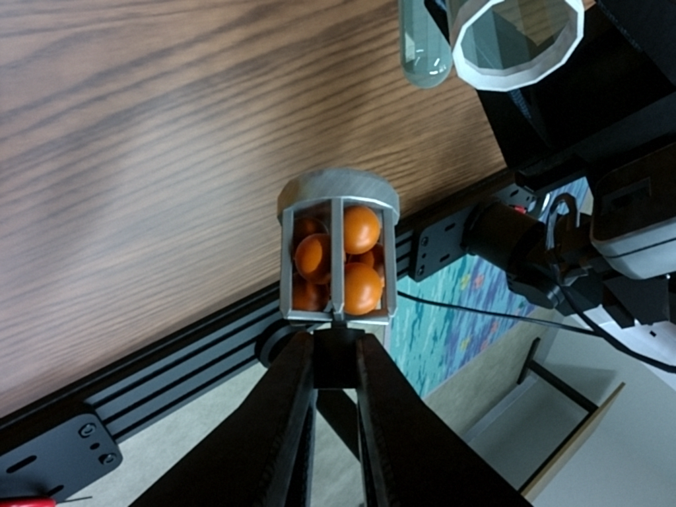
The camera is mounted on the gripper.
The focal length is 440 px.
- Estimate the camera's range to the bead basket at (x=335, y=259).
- 9.2 cm or so.
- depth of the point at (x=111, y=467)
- About 31.2 cm.
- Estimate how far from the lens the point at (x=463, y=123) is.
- Estimated at 42.5 cm.
